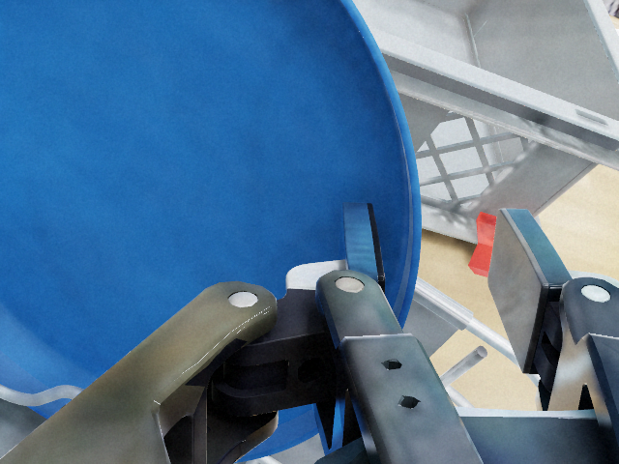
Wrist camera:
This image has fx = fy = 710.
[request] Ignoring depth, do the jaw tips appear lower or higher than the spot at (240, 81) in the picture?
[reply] lower
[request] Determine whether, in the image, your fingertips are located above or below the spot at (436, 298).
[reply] above
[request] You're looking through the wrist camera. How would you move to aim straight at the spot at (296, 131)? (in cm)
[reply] left: 3.2 centimetres and up: 1.9 centimetres
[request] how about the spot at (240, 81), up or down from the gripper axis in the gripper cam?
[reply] up
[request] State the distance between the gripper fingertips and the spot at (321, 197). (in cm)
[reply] 3.4 centimetres
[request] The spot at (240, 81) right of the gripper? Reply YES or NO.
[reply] NO
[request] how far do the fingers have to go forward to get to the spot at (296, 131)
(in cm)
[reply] 2.5 centimetres
